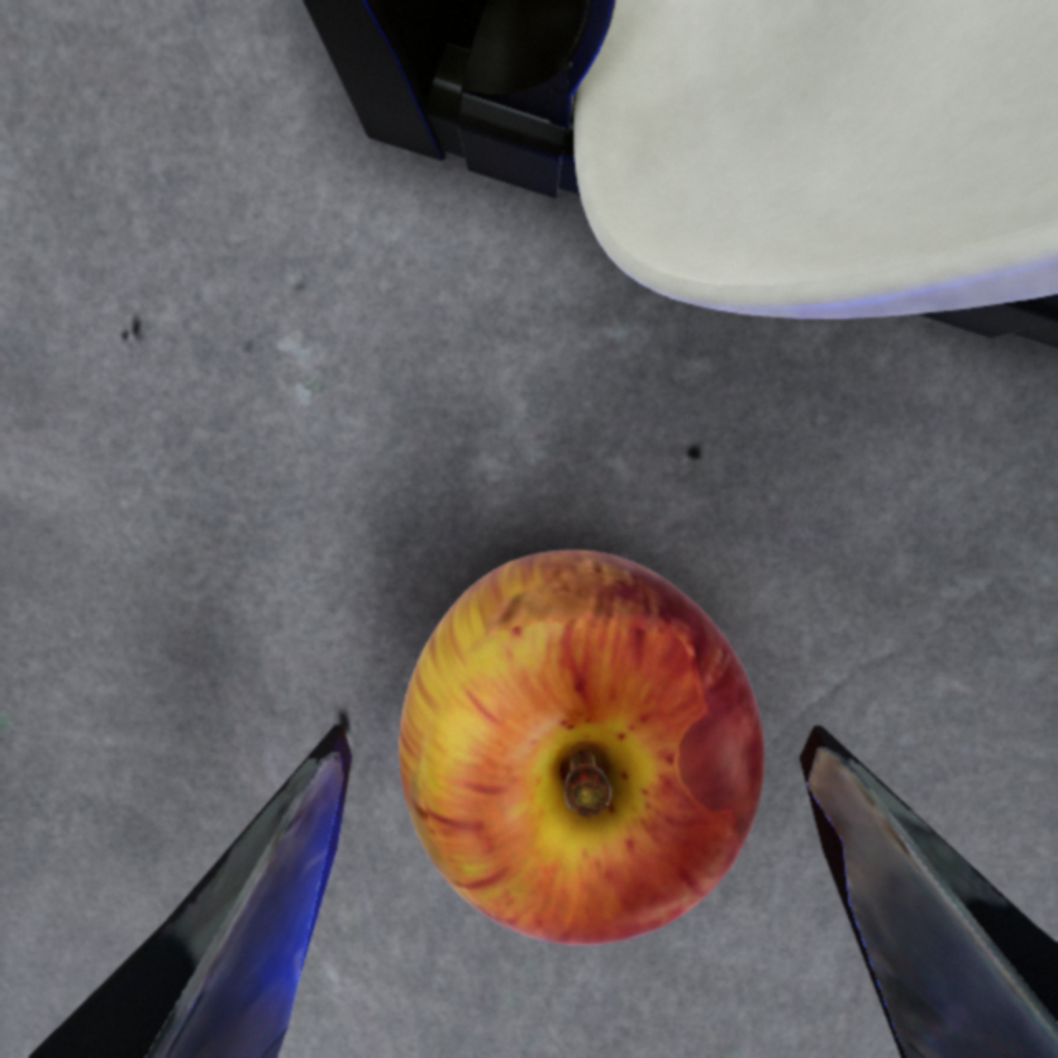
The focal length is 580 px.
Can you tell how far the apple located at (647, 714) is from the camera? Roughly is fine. 0.10 meters
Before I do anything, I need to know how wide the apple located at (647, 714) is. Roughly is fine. 0.06 meters
